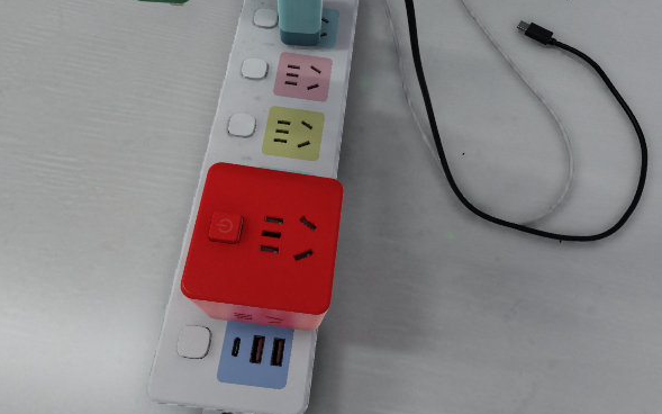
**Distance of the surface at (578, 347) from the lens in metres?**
0.268 metres

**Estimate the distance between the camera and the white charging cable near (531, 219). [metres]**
0.292 metres

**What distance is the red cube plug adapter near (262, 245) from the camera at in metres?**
0.188 metres

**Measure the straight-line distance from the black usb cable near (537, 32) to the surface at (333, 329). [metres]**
0.269 metres

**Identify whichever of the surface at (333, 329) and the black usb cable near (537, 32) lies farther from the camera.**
the black usb cable near (537, 32)

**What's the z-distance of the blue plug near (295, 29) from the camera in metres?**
0.284 metres

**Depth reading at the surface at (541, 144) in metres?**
0.318 metres

